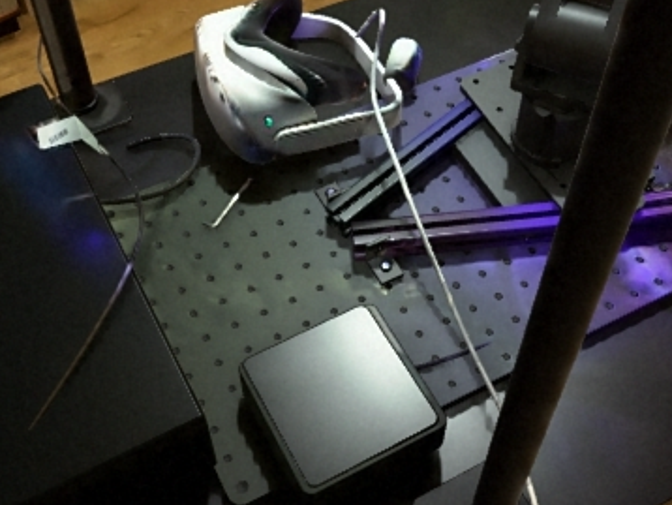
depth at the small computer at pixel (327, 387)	74.5 cm
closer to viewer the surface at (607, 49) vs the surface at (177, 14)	The surface at (607, 49)
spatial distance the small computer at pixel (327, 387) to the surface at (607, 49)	34.0 cm
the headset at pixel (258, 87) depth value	86.0 cm
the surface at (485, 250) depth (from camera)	86.0 cm
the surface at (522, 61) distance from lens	81.9 cm
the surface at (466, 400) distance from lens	79.5 cm
